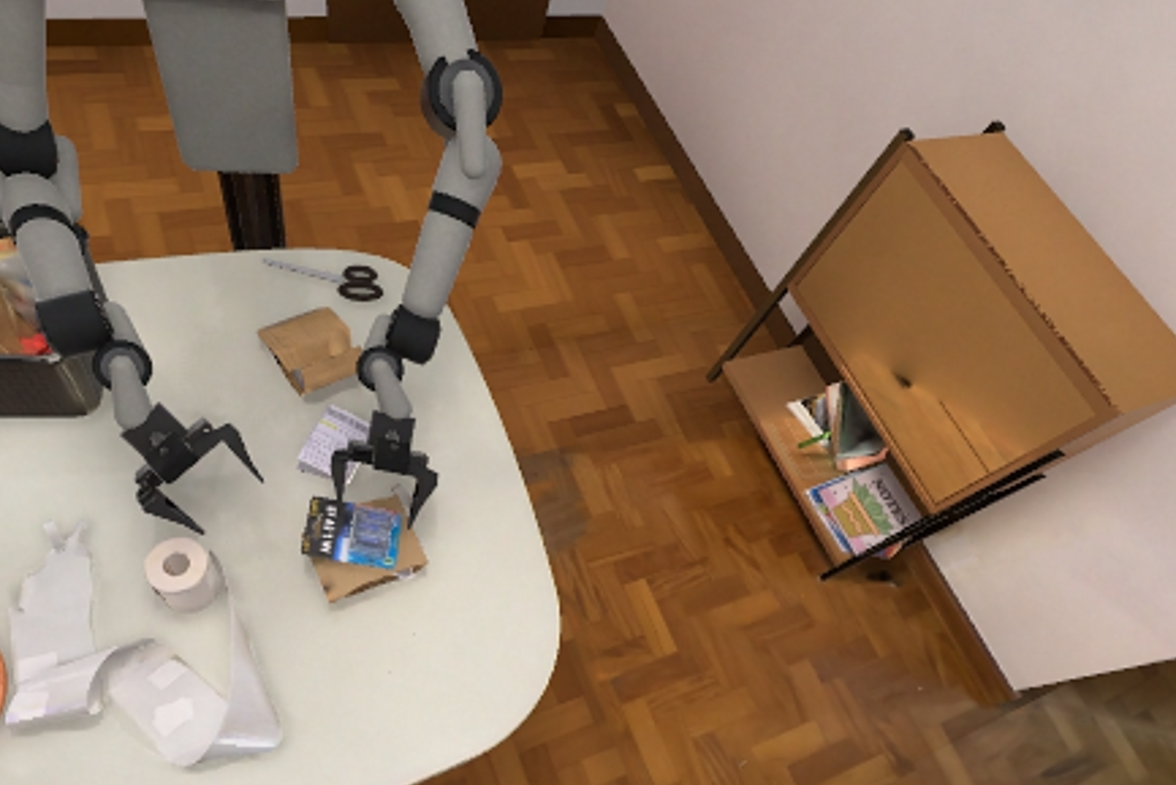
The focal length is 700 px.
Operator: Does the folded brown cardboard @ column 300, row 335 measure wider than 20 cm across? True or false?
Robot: False
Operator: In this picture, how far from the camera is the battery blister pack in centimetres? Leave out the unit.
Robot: 92.5
